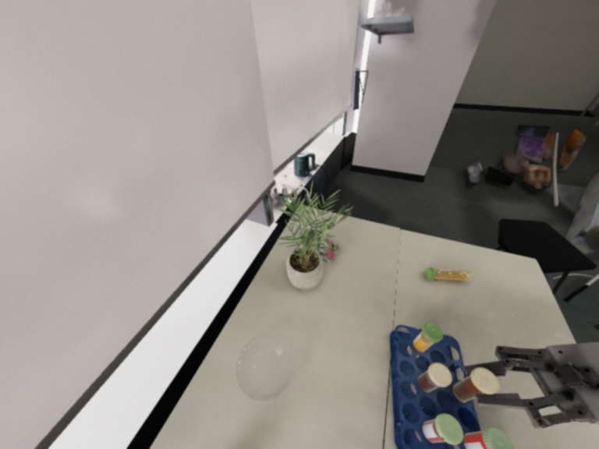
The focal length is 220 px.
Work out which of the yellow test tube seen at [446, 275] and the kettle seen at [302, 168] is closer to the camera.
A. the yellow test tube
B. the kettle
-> A.
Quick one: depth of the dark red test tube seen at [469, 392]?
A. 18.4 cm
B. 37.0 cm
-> B.
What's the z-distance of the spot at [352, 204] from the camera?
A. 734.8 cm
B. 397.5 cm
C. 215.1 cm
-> C.
